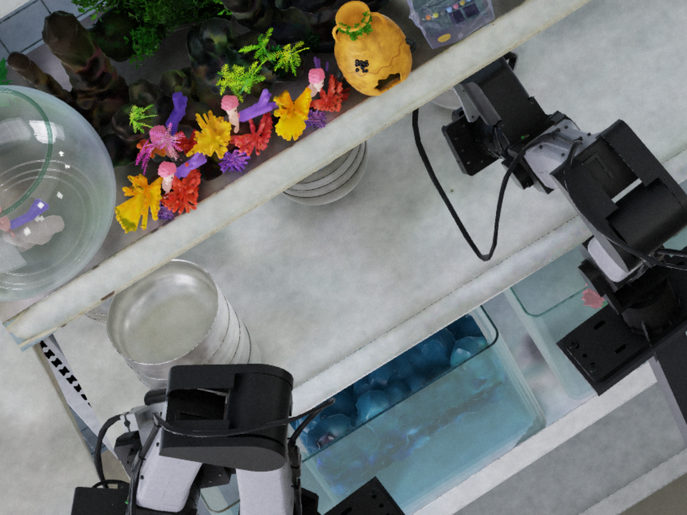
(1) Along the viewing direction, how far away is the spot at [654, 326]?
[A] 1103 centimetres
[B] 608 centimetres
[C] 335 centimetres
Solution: [C]
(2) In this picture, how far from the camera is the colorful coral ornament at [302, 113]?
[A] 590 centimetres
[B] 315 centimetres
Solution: [B]
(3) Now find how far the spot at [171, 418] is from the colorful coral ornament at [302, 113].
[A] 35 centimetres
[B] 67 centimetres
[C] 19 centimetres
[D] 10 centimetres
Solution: [A]
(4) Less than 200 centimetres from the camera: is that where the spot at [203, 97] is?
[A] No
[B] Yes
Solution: [A]
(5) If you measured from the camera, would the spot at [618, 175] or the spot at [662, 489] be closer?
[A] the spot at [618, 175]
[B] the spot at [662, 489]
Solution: [A]
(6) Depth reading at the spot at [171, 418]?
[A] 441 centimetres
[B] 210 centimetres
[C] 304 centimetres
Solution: [C]
